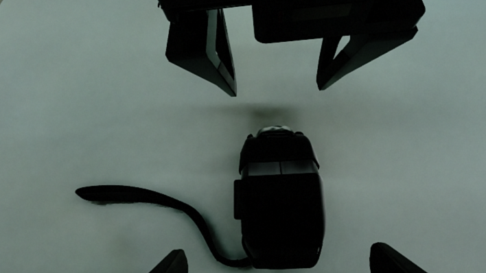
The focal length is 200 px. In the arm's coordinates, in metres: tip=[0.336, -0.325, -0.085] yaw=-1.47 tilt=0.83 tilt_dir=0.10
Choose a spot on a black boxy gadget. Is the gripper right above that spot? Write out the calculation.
Black boxy gadget: at (276, 209)
Where the gripper would land: (274, 252)
Gap right in the picture: about 0.001 m
Gap up in the picture: about 0.020 m
Picture right, in the arm's axes = (cos(yaw), sin(yaw)) = (cos(-1.47), sin(-1.47)) = (0.101, -0.995)
Picture up, in the arm's axes = (-sin(yaw), cos(yaw)) = (0.995, 0.101)
Move = gap right * picture right + gap up * picture up = 0.001 * (0.101, -0.995) + 0.020 * (0.995, 0.101) = (0.020, 0.001) m
New position = tip + move = (0.336, -0.325) + (0.020, 0.001) = (0.356, -0.324) m
Length of the move = sqrt(0.020^2 + 0.001^2) = 0.02002 m
Lined up (within 0.02 m)? 0.02002 >= 0.02, so no
